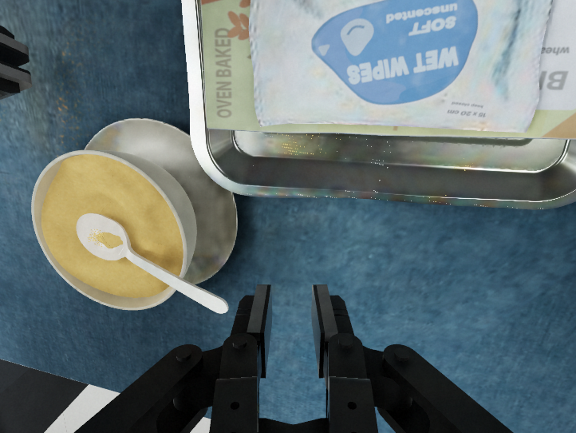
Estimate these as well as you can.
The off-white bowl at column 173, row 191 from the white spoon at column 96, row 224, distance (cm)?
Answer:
7.4
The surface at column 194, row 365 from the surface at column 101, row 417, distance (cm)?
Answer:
2.8
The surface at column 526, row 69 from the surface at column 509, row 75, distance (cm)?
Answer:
0.7
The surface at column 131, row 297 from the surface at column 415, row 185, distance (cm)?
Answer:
22.3
